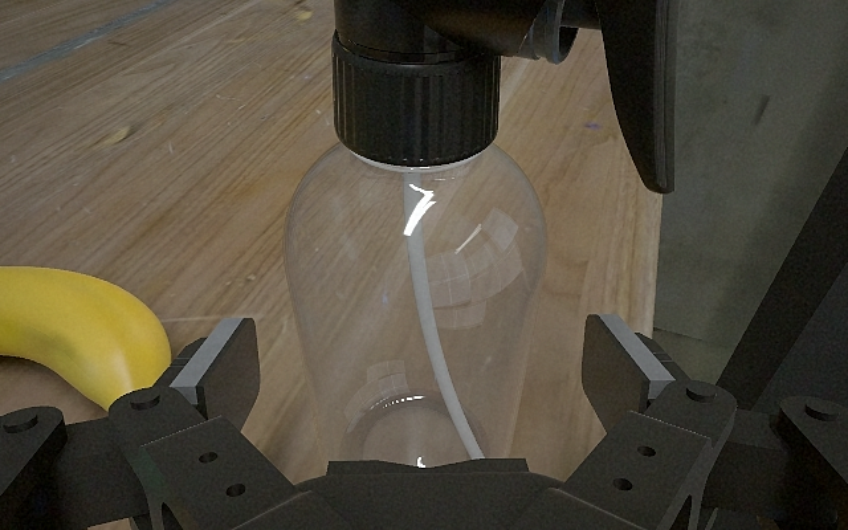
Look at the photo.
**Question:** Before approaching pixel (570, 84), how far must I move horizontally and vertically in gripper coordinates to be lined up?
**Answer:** Right 0.116 metres and up 0.064 metres

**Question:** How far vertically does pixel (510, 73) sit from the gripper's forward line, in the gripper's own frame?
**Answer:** Up 0.071 metres

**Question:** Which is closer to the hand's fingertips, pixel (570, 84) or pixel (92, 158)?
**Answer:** Pixel (92, 158)

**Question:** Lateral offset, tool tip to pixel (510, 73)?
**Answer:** Right 0.074 metres

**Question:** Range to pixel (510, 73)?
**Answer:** About 0.443 metres

